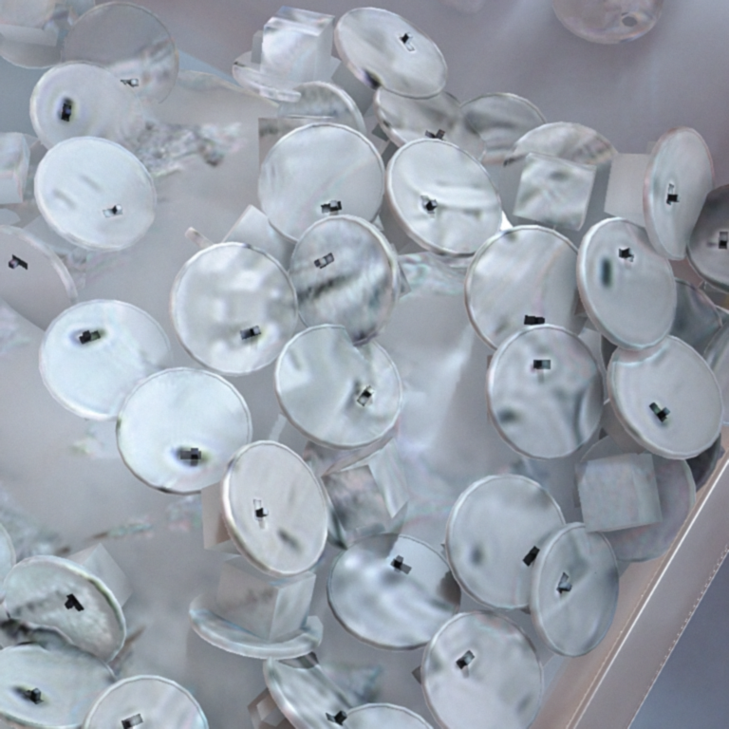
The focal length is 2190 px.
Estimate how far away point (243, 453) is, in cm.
51.0
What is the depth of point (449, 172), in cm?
54.4
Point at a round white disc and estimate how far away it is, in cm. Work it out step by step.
Position in the image: (416, 594)
Opposite edges: (349, 549), (433, 632)
Size in pixels = √((433 - 349)² + (632 - 549)²) = 118 px
Physical size ≈ 3.0 cm
Depth = focal length · physical size / size in pixels = 2190 · 3.0 / 118 = 55.7 cm
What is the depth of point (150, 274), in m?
0.576
